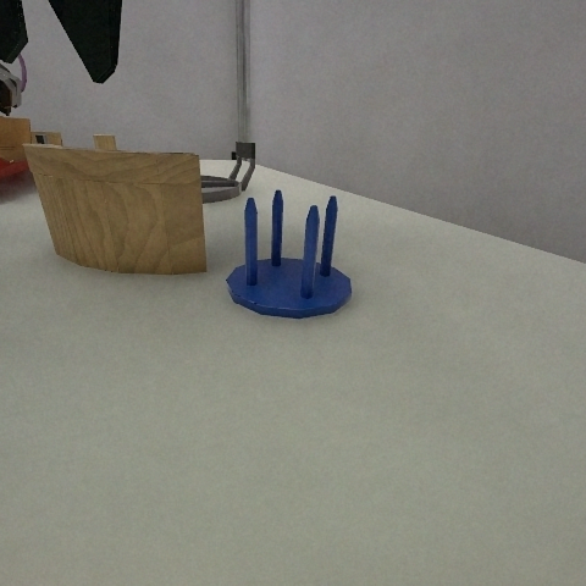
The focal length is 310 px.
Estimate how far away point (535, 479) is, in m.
0.062
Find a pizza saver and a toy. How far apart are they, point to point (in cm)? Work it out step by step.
Pizza saver: pixel (252, 282), depth ≈ 12.5 cm
Toy: pixel (134, 208), depth ≈ 12.9 cm
Offset across the image ≈ 5.7 cm
Depth offset = 12.9 − 12.5 = 0.4 cm
Straight-line distance = √(offset across the image² + depth offset²) = √(5.7² + 0.4²) = 5.7 cm
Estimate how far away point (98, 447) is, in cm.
6.4
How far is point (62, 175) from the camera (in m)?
0.127
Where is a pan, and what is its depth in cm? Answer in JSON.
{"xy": [210, 183], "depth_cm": 36.6}
